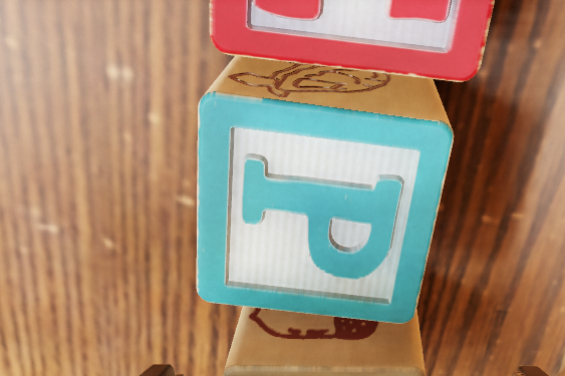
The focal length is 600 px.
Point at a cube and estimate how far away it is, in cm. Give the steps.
Location: (313, 196)
Opposite edges: (197, 176), (439, 203)
Apparent size = √((439 − 197)² + (203 − 176)²) = 244 px
Real size ≈ 2.9 cm
Depth = focal length × real size / apparent size = 600 × 2.9 / 244 = 7.1 cm
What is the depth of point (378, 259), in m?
0.078
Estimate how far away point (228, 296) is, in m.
0.081
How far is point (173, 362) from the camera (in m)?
0.126
